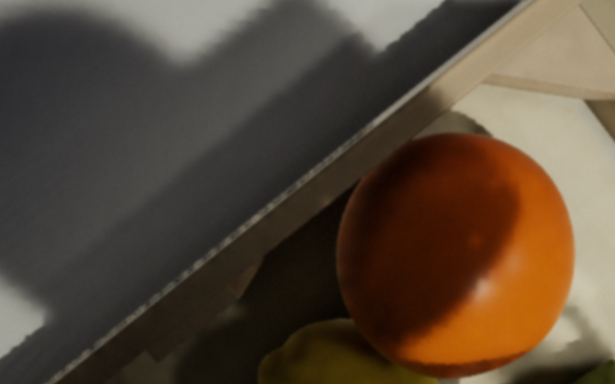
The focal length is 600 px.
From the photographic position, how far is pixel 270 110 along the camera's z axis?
22.2 centimetres

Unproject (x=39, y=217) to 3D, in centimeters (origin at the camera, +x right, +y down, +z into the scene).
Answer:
(-9.7, 0.9, 23.5)

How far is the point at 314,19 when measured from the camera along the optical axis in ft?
0.708

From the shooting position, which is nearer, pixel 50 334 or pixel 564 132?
pixel 564 132

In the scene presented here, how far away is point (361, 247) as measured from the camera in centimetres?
16.5

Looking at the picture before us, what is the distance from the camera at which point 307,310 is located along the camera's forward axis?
22.5 cm

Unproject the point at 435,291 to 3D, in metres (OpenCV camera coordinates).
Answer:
(0.033, 0.025, 0.150)

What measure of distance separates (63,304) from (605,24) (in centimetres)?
21.0

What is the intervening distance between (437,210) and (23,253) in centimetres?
16.3

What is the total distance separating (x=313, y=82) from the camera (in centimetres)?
21.9

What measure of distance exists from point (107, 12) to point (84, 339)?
0.399ft

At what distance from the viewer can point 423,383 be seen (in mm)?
187

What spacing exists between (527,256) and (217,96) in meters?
0.126

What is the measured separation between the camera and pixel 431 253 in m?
0.151

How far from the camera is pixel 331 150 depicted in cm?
22.2
